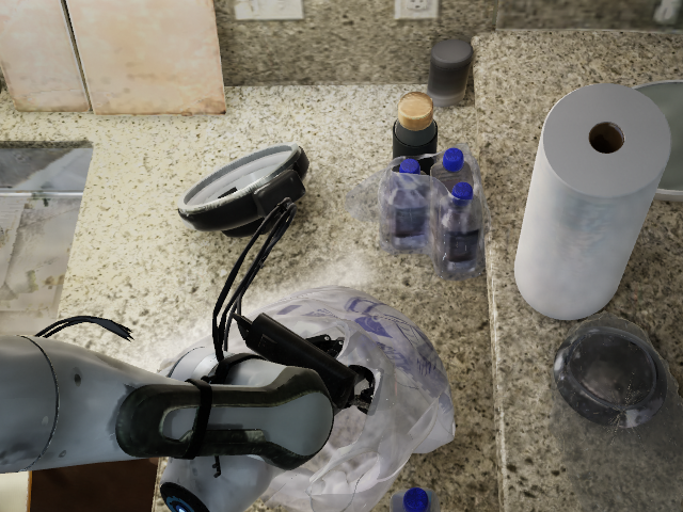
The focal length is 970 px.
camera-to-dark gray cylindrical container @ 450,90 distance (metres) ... 1.66
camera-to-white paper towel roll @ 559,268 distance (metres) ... 1.23
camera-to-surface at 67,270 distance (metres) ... 1.56
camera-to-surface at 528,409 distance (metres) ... 1.27
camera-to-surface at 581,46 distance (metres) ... 1.61
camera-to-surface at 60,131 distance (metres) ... 1.72
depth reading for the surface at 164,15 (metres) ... 1.57
